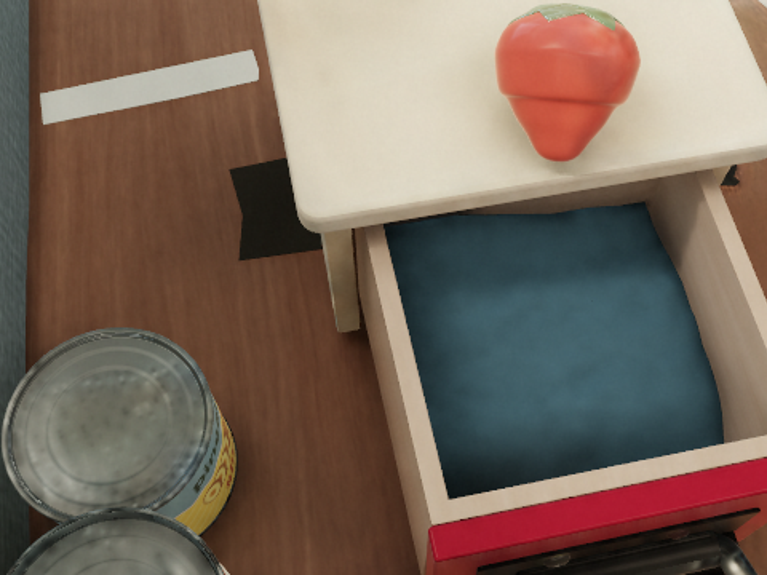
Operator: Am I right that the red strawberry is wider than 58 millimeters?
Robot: No
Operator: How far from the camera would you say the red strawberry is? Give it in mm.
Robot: Depth: 261 millimeters.
